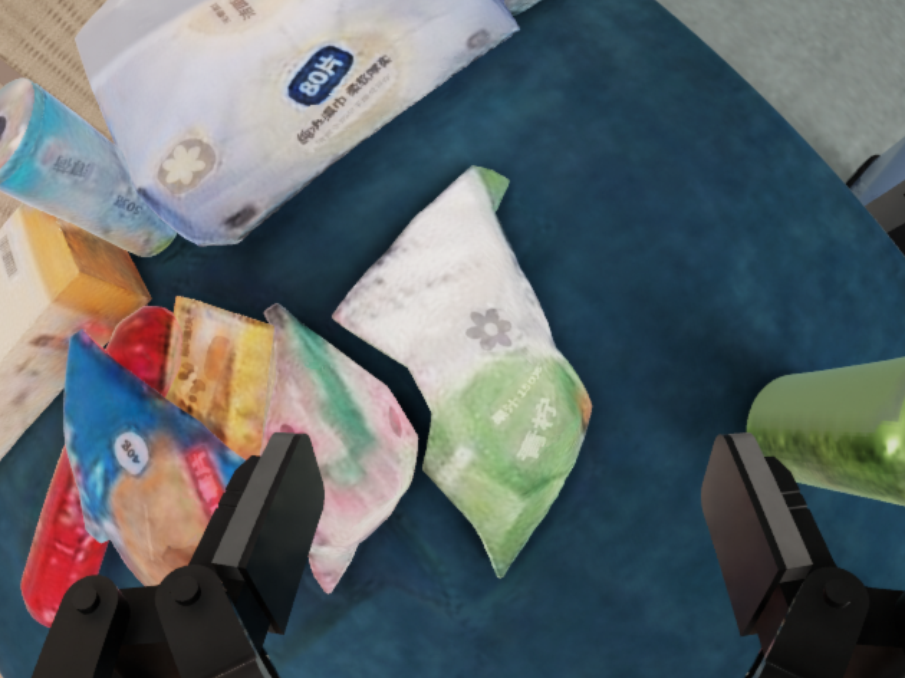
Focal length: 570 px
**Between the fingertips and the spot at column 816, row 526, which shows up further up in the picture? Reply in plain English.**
The fingertips are further up in the picture.

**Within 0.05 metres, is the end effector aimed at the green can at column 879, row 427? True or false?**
False.

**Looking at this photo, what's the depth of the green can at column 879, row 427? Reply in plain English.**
The camera is separated from the green can at column 879, row 427 by 0.156 metres.

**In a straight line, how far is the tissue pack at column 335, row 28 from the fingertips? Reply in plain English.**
Measured from the fingertips, the tissue pack at column 335, row 28 is 0.228 metres away.

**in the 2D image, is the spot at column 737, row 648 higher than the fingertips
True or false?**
False.

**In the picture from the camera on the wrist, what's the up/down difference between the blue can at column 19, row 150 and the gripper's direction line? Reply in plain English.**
To bring the jaws onto the blue can at column 19, row 150 vertically in the wrist view, the gripper should travel 0.063 metres up.

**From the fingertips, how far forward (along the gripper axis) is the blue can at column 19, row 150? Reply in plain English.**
The forward offset of the blue can at column 19, row 150 from the gripper's fingertips along the gripper's pointing direction is 0.091 metres.

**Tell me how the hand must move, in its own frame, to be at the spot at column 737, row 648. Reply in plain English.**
Using the gripper's own axes, the move from the fingertips to the spot at column 737, row 648 is 0.125 metres right, 0.207 metres down and 0.048 metres forward.

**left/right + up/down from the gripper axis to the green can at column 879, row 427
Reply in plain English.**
Aligning the claw with the green can at column 879, row 427 in the gripper's frame takes 0.120 metres right and 0.024 metres down.

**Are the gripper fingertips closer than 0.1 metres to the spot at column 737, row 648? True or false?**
False.

